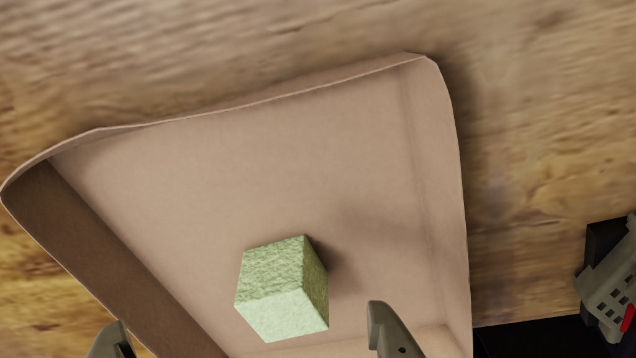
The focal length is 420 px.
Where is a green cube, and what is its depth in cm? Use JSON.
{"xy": [279, 277], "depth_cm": 18.8}
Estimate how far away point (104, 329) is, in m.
0.099
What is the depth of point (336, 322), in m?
0.252
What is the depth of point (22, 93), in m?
0.161
